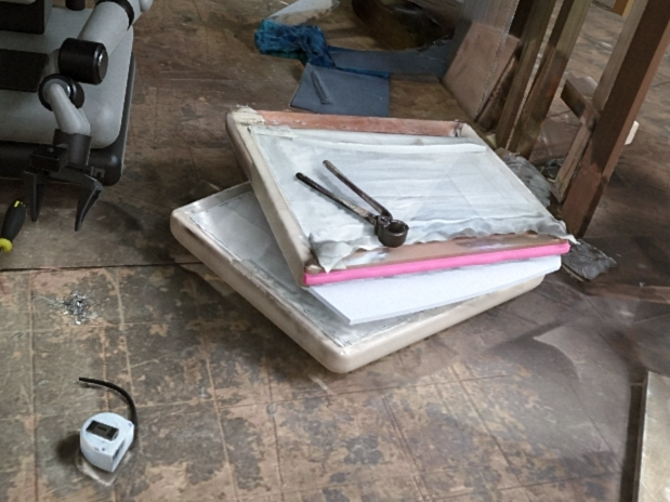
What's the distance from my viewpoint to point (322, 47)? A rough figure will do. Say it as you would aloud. two hundred twenty-six centimetres
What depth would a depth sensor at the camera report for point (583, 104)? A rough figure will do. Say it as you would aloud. one hundred seventy-six centimetres
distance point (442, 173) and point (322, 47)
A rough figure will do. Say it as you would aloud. eighty-four centimetres
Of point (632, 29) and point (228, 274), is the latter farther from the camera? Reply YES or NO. NO
